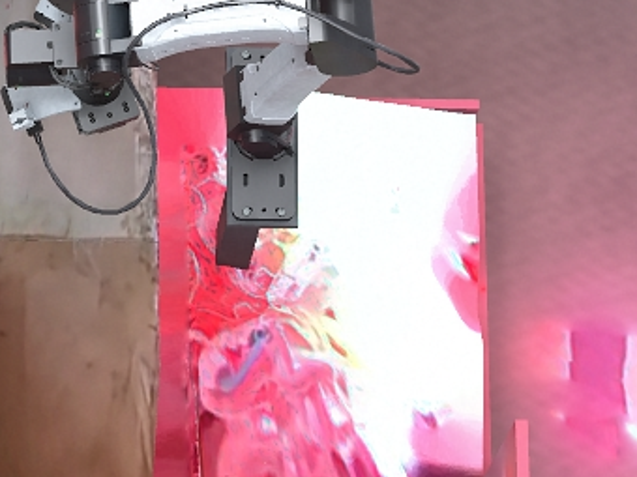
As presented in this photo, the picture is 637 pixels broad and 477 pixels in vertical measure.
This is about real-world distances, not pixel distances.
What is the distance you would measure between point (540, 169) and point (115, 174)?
3.098 feet

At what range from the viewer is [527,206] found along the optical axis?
17.660 ft

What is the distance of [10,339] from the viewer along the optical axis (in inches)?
178.91

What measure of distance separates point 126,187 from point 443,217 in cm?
66.5

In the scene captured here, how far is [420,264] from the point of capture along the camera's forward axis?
510.3cm

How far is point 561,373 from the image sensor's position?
17.460 ft

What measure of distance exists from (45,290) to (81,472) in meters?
0.210

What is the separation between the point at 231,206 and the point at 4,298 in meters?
0.273

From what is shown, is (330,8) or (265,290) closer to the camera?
(330,8)

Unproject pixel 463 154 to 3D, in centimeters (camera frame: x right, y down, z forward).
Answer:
(18.3, -10.6, 520.5)

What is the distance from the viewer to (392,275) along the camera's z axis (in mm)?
5094

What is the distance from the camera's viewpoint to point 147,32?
420.1 cm

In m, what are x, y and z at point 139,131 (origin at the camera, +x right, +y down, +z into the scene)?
(-0.201, -0.120, 4.627)

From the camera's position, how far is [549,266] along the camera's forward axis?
536.2 cm

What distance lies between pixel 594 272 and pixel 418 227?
34.1 centimetres

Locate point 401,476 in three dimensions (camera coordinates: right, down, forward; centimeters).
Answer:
(10.3, 29.3, 507.0)

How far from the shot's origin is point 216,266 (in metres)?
5.053

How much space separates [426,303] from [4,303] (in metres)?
0.699

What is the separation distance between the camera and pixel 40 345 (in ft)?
14.914
